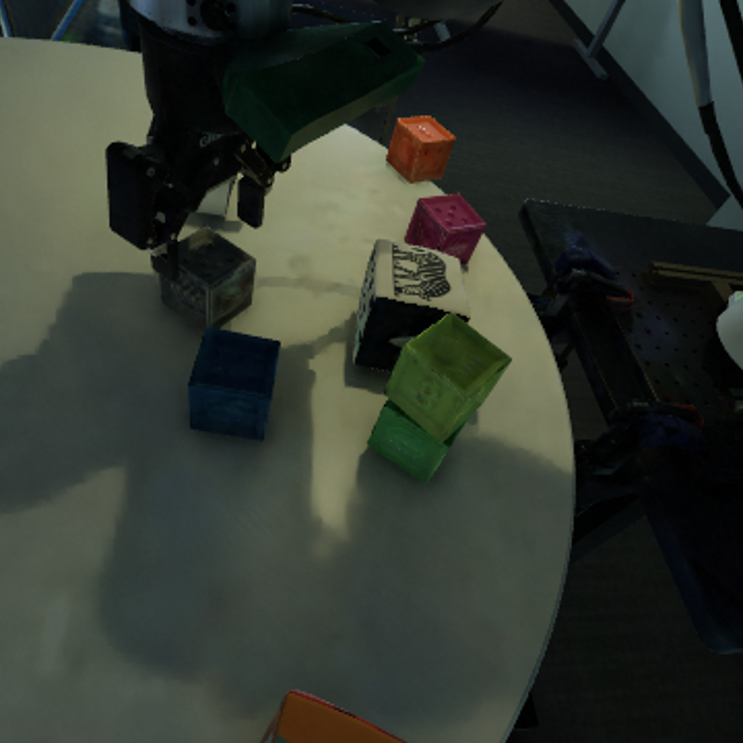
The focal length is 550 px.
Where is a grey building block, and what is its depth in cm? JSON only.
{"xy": [205, 296], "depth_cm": 43.2}
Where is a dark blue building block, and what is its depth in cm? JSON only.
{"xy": [240, 378], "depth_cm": 37.8}
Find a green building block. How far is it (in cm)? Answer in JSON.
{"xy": [399, 444], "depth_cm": 40.9}
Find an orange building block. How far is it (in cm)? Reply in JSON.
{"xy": [413, 162], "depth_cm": 66.5}
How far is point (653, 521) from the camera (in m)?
0.515
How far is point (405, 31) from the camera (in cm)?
40.0
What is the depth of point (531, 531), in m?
0.414
